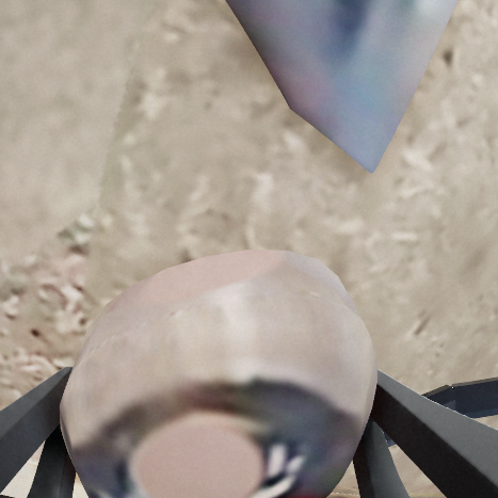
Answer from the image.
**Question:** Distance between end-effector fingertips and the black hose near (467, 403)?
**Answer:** 9.9 cm

